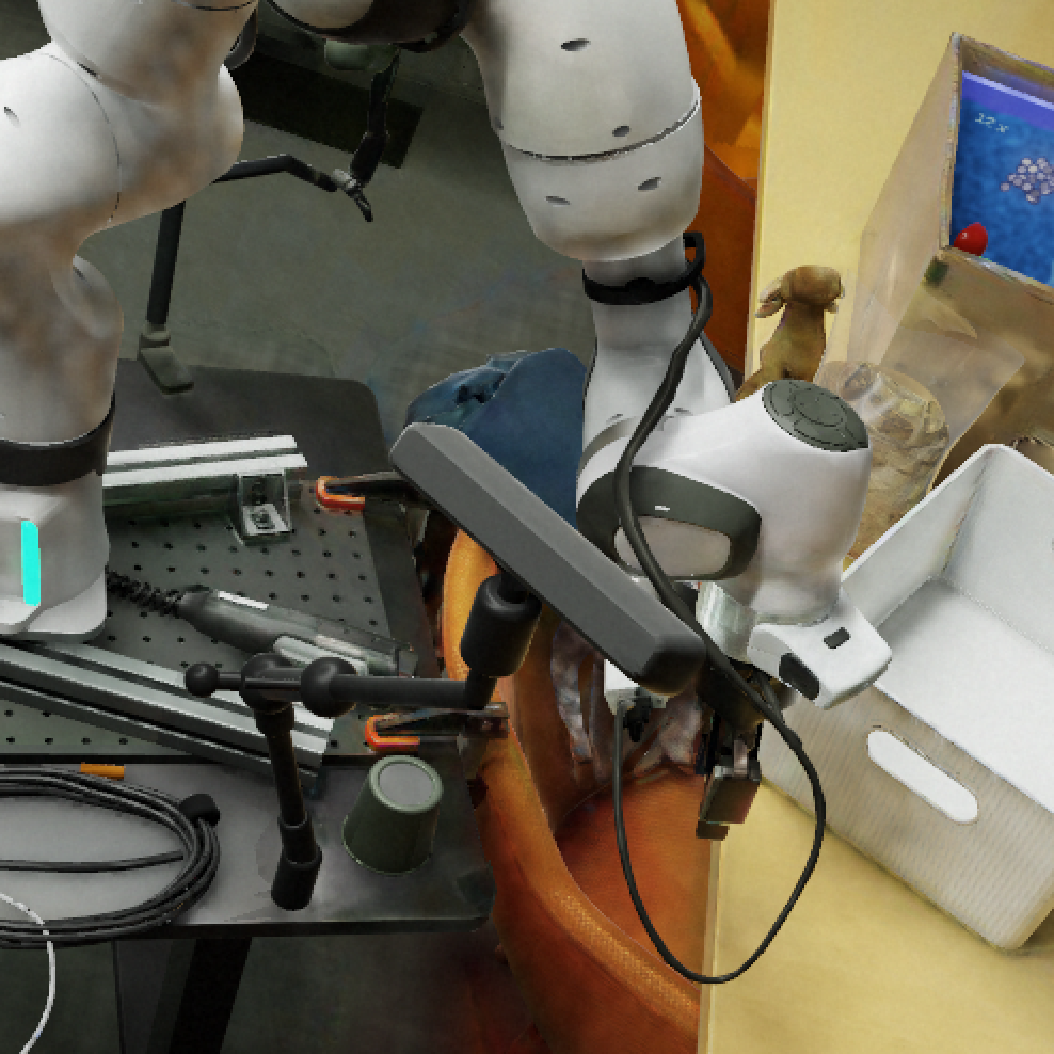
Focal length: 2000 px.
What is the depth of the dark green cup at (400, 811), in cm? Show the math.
Physical size: about 8.4 cm
Opposite edges: (371, 870), (424, 764)
Size in pixels = sqrt((424 - 371)^2 + (870 - 764)^2) = 119 px
Depth = focal length * physical size / size in pixels = 2000 * 8.4 / 119 = 141.2 cm
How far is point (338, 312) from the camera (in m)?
3.147
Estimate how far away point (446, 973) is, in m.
2.322
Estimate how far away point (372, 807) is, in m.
1.388
